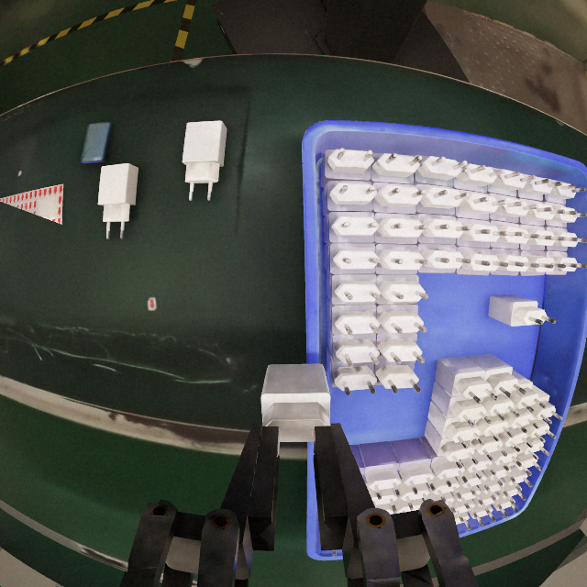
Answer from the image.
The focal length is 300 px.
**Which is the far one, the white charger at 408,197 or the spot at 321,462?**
the white charger at 408,197

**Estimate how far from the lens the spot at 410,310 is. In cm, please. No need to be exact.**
24 cm

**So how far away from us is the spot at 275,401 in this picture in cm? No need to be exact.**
16 cm

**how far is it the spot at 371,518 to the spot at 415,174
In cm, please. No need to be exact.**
24 cm

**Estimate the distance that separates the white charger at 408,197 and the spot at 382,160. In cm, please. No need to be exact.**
3 cm

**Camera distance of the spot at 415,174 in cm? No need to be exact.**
23 cm

